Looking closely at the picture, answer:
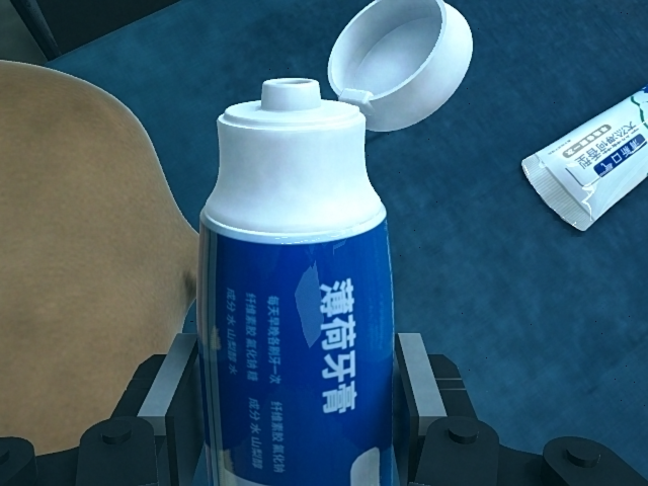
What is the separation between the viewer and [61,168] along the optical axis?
256 millimetres

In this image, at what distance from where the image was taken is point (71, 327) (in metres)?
0.229

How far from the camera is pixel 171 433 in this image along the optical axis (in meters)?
0.121

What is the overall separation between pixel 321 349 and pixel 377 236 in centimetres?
2.3

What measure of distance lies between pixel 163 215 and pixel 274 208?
0.590 ft

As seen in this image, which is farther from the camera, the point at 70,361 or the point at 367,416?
the point at 70,361

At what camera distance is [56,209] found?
252 mm

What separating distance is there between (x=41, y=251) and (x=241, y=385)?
146 millimetres

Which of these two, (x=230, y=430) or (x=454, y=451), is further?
(x=230, y=430)

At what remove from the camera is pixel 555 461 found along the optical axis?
10.6 centimetres

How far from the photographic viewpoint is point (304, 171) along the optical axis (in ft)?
0.383

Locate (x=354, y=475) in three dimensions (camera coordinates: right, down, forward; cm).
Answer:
(0.6, 4.8, 13.7)

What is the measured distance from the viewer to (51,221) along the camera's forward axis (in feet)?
0.820

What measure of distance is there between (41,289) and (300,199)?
14.9 cm

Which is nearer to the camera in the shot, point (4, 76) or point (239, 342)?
point (239, 342)

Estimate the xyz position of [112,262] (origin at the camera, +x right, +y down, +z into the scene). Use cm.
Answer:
(-8.1, 0.8, 25.5)

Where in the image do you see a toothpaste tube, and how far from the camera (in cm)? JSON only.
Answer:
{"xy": [604, 146], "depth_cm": 39.6}

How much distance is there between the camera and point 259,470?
0.134m
